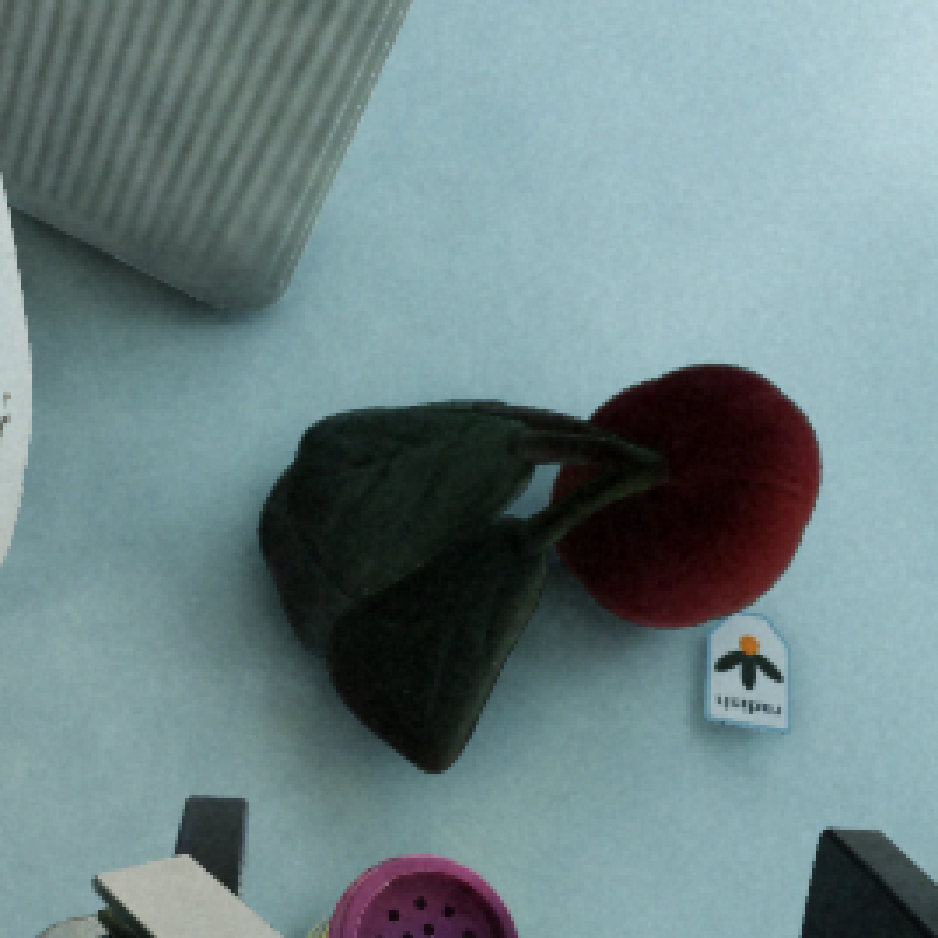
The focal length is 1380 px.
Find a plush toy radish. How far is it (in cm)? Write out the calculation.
Pixel: (715, 481)
Edge pixels: (280, 600), (800, 542)
Size in the image = √((800 - 280)² + (600 - 542)²) = 523 px
Actual size ≈ 15.9 cm
Depth = focal length · actual size / size in the image = 1380 · 15.9 / 523 = 42.0 cm
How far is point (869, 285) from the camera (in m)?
0.564
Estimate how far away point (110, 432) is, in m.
0.422
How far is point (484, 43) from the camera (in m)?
0.532
